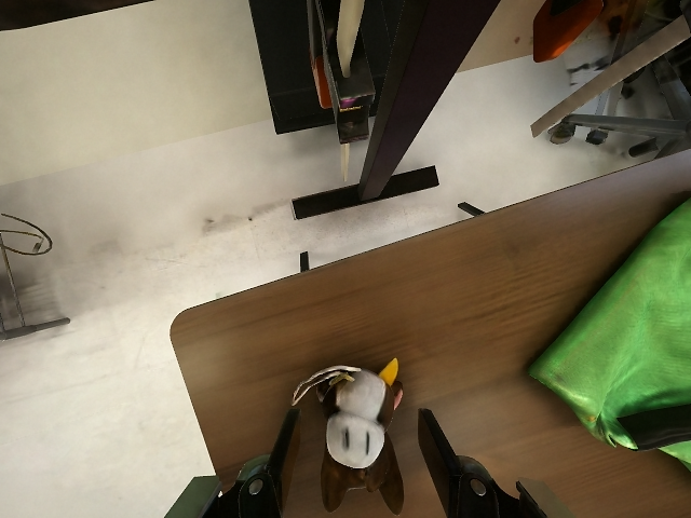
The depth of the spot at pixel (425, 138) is 849mm.
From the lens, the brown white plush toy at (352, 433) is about 100mm away.
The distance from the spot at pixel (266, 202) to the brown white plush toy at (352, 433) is 866mm.
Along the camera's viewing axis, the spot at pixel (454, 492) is 86mm out.
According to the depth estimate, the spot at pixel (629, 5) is 849mm from the camera.
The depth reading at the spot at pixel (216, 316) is 135mm.
